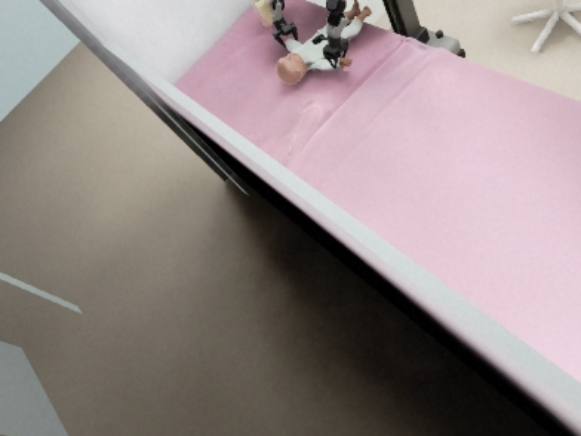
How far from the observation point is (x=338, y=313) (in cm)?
248.4

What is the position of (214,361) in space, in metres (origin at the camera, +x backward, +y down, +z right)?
(-2.669, 0.738, -0.393)

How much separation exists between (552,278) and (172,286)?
2167 mm

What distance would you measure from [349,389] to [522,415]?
0.71 metres

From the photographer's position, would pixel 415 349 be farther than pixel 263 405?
No

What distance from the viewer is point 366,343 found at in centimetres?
235.1

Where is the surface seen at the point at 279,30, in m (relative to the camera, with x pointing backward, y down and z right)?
(-2.333, -0.861, -0.050)

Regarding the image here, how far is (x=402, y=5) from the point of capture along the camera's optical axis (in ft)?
8.48

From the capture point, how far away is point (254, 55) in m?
2.52

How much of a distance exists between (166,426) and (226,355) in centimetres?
45.0

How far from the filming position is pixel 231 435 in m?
2.43

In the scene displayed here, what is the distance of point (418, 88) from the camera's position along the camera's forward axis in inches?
77.03

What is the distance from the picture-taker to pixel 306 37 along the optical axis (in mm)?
2409

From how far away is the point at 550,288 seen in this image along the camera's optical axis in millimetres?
1412

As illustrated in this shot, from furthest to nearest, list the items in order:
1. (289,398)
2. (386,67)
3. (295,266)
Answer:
(295,266), (289,398), (386,67)

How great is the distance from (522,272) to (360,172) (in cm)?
67.3

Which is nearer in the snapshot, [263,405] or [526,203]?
[526,203]

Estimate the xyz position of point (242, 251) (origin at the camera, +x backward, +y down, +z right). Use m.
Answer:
(-2.932, 0.190, -0.274)

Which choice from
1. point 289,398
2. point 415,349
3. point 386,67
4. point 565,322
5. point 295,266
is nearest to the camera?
point 565,322

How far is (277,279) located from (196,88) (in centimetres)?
107.6

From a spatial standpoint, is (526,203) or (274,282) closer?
(526,203)

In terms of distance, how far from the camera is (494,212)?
5.209 feet

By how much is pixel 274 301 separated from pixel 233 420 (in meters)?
0.60
